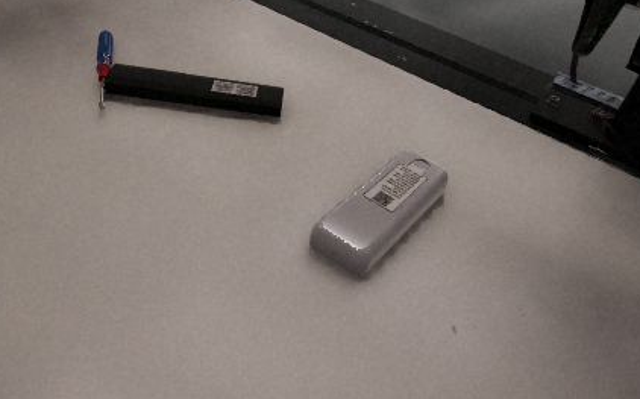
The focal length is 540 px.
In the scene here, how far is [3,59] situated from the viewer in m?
0.481

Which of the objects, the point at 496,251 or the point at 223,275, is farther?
the point at 496,251

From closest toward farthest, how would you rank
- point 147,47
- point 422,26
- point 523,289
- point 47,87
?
point 523,289 < point 47,87 < point 147,47 < point 422,26

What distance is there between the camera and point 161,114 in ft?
1.496

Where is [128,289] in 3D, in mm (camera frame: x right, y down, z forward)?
(-115, 54, 317)

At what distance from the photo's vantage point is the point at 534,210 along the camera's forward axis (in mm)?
439

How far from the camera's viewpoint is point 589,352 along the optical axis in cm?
33.9

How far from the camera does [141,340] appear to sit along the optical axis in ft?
0.960

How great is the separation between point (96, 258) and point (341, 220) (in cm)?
15.9

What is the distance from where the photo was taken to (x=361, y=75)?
565mm

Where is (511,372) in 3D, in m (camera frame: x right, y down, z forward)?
(0.112, 0.101, 0.318)

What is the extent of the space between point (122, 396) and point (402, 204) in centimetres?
22.0

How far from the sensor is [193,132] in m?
0.444

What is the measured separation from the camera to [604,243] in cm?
42.2

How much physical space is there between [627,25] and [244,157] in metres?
0.665

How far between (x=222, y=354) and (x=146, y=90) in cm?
26.0

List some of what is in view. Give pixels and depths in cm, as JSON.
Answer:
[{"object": "white remote battery cover", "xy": [387, 194], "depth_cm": 39.0}, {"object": "white remote control", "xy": [370, 228], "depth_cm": 36.1}]

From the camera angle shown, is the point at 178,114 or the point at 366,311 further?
the point at 178,114
